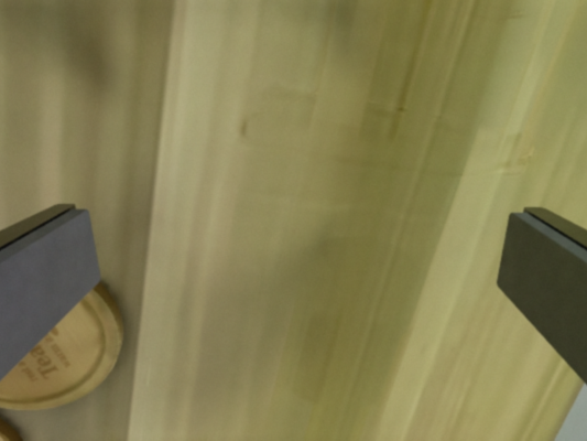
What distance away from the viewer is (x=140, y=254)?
181 millimetres

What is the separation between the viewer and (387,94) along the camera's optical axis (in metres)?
0.178

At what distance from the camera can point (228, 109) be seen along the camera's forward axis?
6.59 inches

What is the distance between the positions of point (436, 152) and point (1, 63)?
0.591 feet

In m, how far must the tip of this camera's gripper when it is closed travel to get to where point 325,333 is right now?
0.138

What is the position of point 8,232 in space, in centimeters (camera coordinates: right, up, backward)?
(-5.1, -0.2, -7.3)

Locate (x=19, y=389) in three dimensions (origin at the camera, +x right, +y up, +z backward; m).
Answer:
(-0.123, -0.076, -0.183)

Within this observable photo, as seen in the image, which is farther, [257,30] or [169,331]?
[169,331]

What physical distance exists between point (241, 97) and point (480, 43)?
0.107m

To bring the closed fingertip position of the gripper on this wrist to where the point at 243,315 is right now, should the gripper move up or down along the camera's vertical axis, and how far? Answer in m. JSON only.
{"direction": "down", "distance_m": 0.041}

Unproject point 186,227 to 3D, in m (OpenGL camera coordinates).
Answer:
(-0.048, -0.003, -0.181)

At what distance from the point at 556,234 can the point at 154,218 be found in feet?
0.492

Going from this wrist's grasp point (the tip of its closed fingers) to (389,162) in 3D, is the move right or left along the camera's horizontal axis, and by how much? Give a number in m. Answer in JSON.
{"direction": "right", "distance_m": 0.044}

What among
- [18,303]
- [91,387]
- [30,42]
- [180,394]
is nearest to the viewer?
[18,303]

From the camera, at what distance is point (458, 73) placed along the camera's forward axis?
7.10 inches

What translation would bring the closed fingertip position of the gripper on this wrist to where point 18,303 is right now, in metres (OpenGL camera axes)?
(-0.046, -0.008, 0.023)

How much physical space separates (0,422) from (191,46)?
0.636 feet

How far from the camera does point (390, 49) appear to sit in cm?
17.1

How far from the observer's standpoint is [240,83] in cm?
16.5

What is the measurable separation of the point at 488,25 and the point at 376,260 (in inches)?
4.59

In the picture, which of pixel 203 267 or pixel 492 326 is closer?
pixel 203 267

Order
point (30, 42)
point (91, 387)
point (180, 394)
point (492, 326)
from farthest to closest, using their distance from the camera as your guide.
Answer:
1. point (492, 326)
2. point (180, 394)
3. point (91, 387)
4. point (30, 42)

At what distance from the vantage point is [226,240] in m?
0.187

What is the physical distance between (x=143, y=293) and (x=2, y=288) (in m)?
0.129

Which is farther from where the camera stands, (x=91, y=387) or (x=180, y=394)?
(x=180, y=394)

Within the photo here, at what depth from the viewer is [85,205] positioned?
0.557 feet

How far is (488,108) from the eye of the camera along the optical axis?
0.619 ft
